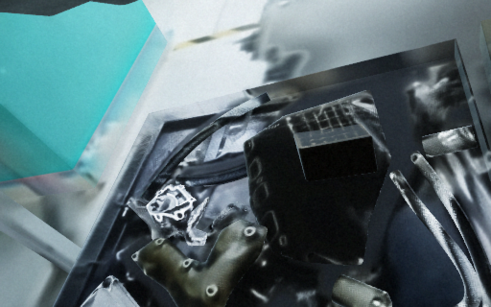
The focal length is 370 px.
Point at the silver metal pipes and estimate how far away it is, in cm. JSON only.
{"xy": [482, 277], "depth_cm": 41.3}
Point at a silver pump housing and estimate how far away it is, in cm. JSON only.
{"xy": [172, 204], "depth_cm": 70.9}
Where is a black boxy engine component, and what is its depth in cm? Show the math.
Location: (320, 178)
Edge pixels: (252, 211), (388, 169)
Size in pixels = √((388 - 252)² + (211 - 169)²) = 142 px
Physical size ≈ 21.4 cm
Distance from the camera = focal length × physical size / size in pixels = 370 × 21.4 / 142 = 55.8 cm
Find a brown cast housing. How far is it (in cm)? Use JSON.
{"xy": [231, 254], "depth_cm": 53.2}
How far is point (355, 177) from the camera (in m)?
0.553
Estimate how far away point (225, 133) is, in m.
0.829
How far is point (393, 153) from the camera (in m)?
0.624
